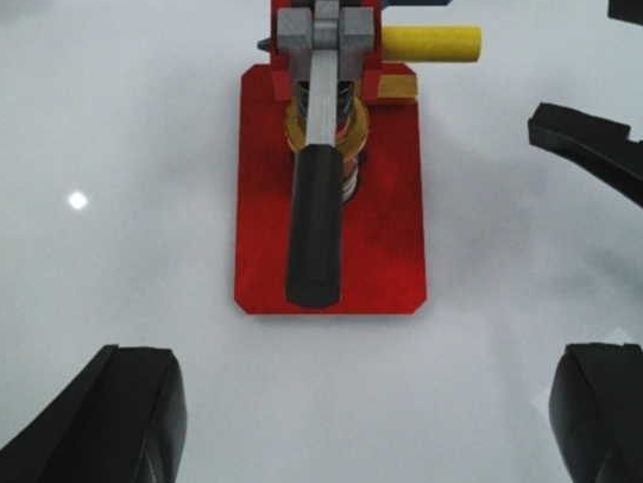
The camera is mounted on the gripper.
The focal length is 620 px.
The image puts the lever at (319, 229) at a depth of 7.2 in.
Checking the point at (424, 264) against the point at (106, 432), the one with less depth is the point at (106, 432).
The point at (334, 176) lies at roughly 7.7 in from the camera.
For the point at (57, 440) versus the point at (256, 231), closer to the camera is the point at (57, 440).
The estimated distance from the point at (106, 432) to the lever at (319, 229) is 3.9 in.
